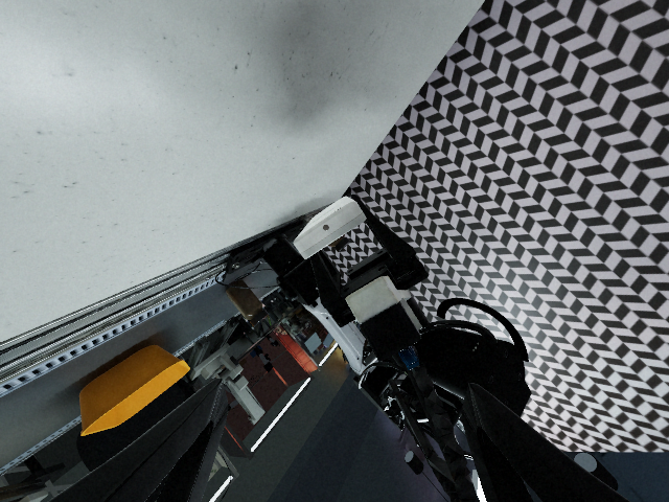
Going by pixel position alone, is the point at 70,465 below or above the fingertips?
below

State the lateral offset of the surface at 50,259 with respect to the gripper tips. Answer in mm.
left by 233 mm

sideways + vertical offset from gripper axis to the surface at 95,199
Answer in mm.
left by 185 mm / up by 55 mm

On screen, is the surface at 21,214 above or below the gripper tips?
above

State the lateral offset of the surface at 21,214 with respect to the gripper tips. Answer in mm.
left by 206 mm

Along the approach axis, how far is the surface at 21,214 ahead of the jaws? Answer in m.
0.078 m

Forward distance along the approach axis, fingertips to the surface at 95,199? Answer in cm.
10.8 cm

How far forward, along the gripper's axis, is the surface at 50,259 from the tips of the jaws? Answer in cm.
10.1 cm

